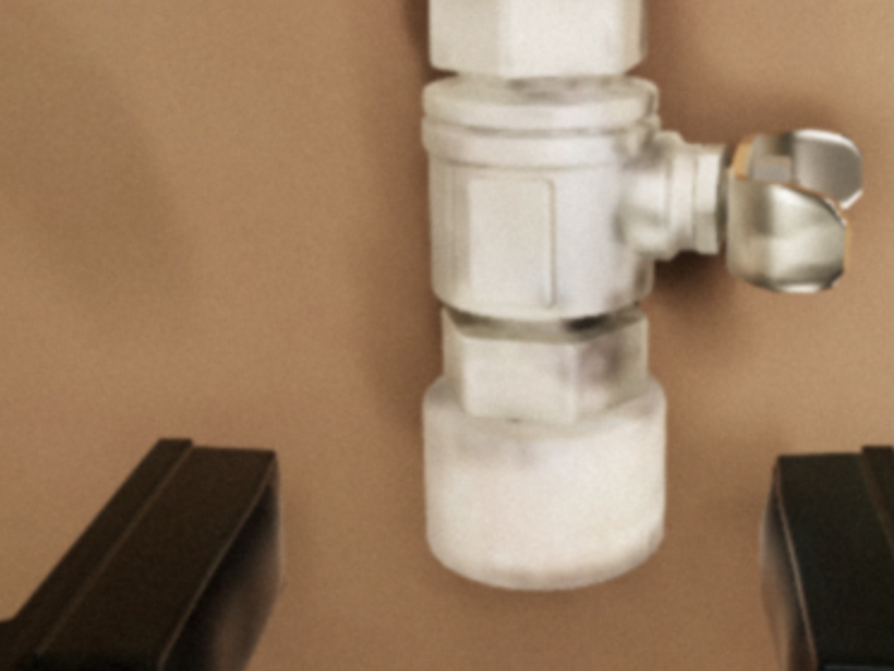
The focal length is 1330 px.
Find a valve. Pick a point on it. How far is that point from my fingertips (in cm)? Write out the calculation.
Where the fingertips would meet: at (533, 485), depth ≈ 17.5 cm
Valve: at (559, 41), depth ≈ 16.3 cm
Ahead = object depth - fingertip depth = 16.3 - 17.5 = -1.2 cm
Right of the fingertips ≈ 0.4 cm
Down from the fingertips ≈ -5.7 cm
Straight-line distance = sqrt(ahead^2 + right^2 + down^2) = sqrt((-1.2)^2 + 0.4^2 + (-5.7)^2) = 5.8 cm
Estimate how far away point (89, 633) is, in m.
0.123
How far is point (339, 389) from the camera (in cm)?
20.4
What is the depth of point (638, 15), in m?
0.172
